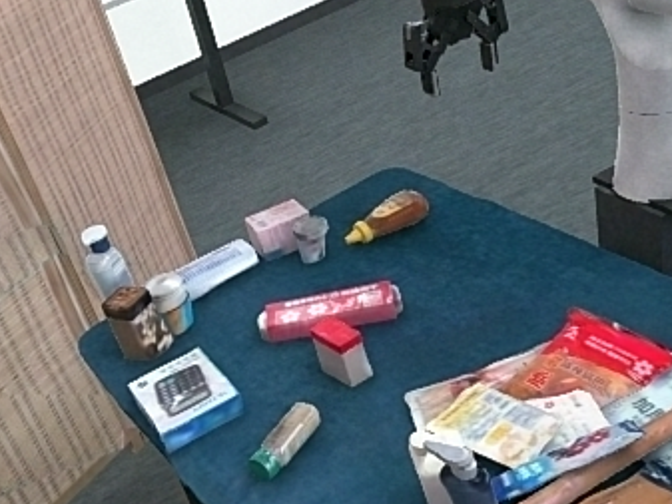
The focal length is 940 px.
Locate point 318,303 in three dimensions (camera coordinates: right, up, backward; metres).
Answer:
(-0.028, -0.078, -1.408)

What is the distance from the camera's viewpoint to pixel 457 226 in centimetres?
157.3

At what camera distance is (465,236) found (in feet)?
5.059

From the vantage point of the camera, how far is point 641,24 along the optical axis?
4.648ft

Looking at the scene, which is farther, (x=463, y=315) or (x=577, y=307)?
(x=463, y=315)

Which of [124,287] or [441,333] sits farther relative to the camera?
[124,287]

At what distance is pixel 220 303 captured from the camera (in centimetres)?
152.7

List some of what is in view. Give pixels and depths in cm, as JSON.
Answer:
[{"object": "dark pump bottle", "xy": [465, 497], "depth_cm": 94.6}]

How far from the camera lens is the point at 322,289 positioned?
1498 mm

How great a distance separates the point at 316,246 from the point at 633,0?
1.908ft

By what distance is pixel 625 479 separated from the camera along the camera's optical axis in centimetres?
105.4

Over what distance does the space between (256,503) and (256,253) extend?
1.803ft

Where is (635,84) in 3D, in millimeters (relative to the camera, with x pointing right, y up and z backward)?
(428, 239, -1428)

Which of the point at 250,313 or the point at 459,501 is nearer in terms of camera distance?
the point at 459,501

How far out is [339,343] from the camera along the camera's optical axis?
4.074 feet

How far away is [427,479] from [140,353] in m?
0.575

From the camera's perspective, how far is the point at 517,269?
143.2 cm

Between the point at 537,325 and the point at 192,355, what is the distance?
1.603 ft
